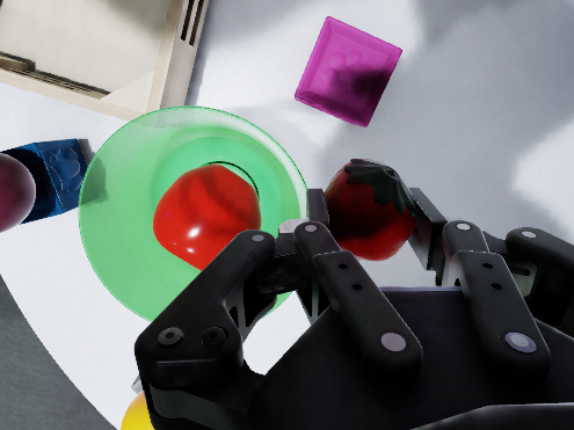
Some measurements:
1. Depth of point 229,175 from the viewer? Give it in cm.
Approx. 25.7 centimetres
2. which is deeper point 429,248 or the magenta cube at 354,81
The magenta cube at 354,81
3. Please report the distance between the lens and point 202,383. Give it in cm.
Approx. 8.1 centimetres
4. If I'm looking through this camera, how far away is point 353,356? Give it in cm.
Approx. 8.1 centimetres
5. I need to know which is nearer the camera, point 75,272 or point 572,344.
Point 572,344
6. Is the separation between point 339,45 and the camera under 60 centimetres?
Yes
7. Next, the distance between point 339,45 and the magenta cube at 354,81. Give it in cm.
Approx. 2.5 centimetres
